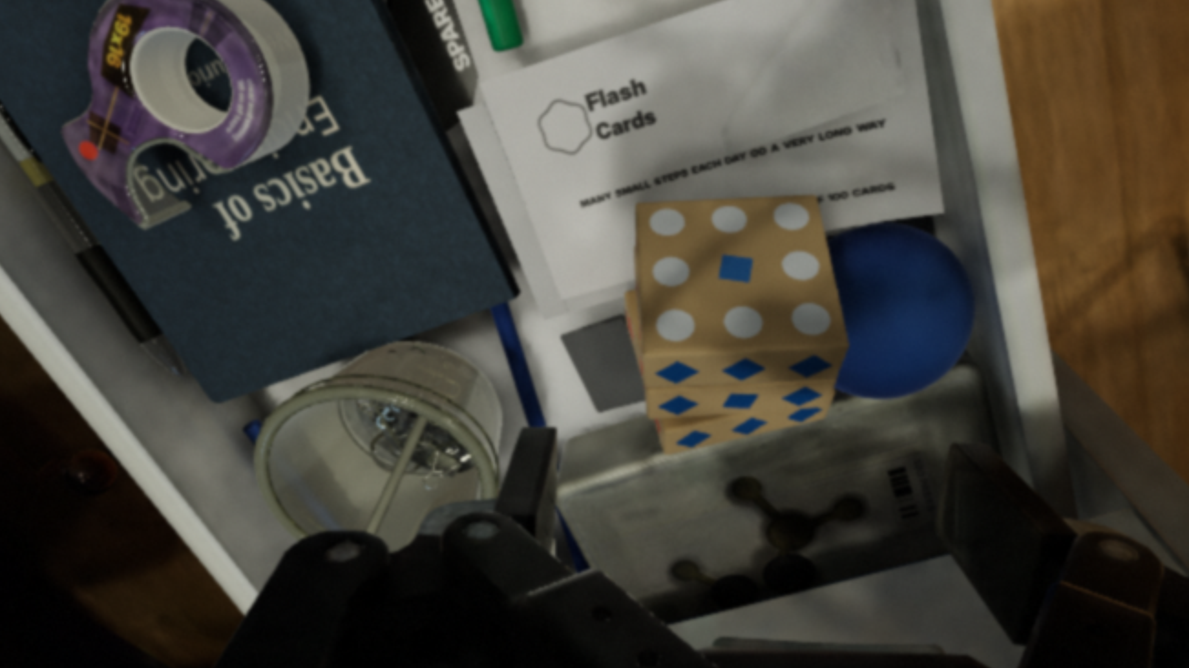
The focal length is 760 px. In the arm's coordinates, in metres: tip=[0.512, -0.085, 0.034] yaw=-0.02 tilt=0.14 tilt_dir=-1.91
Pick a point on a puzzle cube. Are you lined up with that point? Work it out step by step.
Puzzle cube: pixel (768, 364)
Where the gripper would land: (729, 360)
Gap right in the picture ≈ 0.011 m
Gap up in the picture ≈ -0.002 m
Picture right, in the arm's axes = (cos(yaw), sin(yaw)) = (cos(-0.02), sin(-0.02)) = (1.000, -0.020)
Picture up, in the arm's axes = (-sin(yaw), cos(yaw)) = (0.020, 1.000)
Move = gap right × picture right + gap up × picture up = 0.011 × (1.000, -0.020) + (-0.002) × (0.020, 1.000) = (0.011, -0.002) m
Goal = tip + move = (0.512, -0.085) + (0.011, -0.002) = (0.523, -0.087) m
Distance to move = √(0.011² + (-0.002)²) = 0.011 m
Lined up (within 0.02 m)? 0.011 < 0.02, so yes
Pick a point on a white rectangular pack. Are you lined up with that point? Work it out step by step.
White rectangular pack: pixel (572, 146)
Where the gripper would land: (729, 360)
Gap right in the picture ≈ -0.051 m
Gap up in the picture ≈ 0.041 m
Picture right, in the arm's axes = (cos(yaw), sin(yaw)) = (cos(-0.02), sin(-0.02)) = (1.000, -0.020)
Picture up, in the arm's axes = (-sin(yaw), cos(yaw)) = (0.020, 1.000)
Move = gap right × picture right + gap up × picture up = -0.051 × (1.000, -0.020) + 0.041 × (0.020, 1.000) = (-0.050, 0.042) m
Goal = tip + move = (0.512, -0.085) + (-0.050, 0.042) = (0.462, -0.043) m
Distance to move = √((-0.050)² + 0.042²) = 0.065 m
Lined up (within 0.02 m)? 0.065 ≥ 0.02, so no
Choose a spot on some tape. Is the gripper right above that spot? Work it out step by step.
Tape: pixel (110, 141)
Where the gripper would land: (729, 360)
Gap right in the picture ≈ -0.185 m
Gap up in the picture ≈ 0.040 m
Picture right, in the arm's axes = (cos(yaw), sin(yaw)) = (cos(-0.02), sin(-0.02)) = (1.000, -0.020)
Picture up, in the arm's axes = (-sin(yaw), cos(yaw)) = (0.020, 1.000)
Move = gap right × picture right + gap up × picture up = -0.185 × (1.000, -0.020) + 0.040 × (0.020, 1.000) = (-0.184, 0.044) m
Goal = tip + move = (0.512, -0.085) + (-0.184, 0.044) = (0.328, -0.041) m
Distance to move = √((-0.184)² + 0.044²) = 0.189 m
Lined up (within 0.02 m)? 0.189 ≥ 0.02, so no
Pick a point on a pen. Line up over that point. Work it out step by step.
Pen: pixel (30, 168)
Where the gripper would land: (729, 360)
Gap right in the picture ≈ -0.235 m
Gap up in the picture ≈ 0.023 m
Picture right, in the arm's axes = (cos(yaw), sin(yaw)) = (cos(-0.02), sin(-0.02)) = (1.000, -0.020)
Picture up, in the arm's axes = (-sin(yaw), cos(yaw)) = (0.020, 1.000)
Move = gap right × picture right + gap up × picture up = -0.235 × (1.000, -0.020) + 0.023 × (0.020, 1.000) = (-0.235, 0.028) m
Goal = tip + move = (0.512, -0.085) + (-0.235, 0.028) = (0.277, -0.057) m
Distance to move = √((-0.235)² + 0.028²) = 0.237 m
Lined up before moving (within 0.02 m)? 0.237 ≥ 0.02, so no
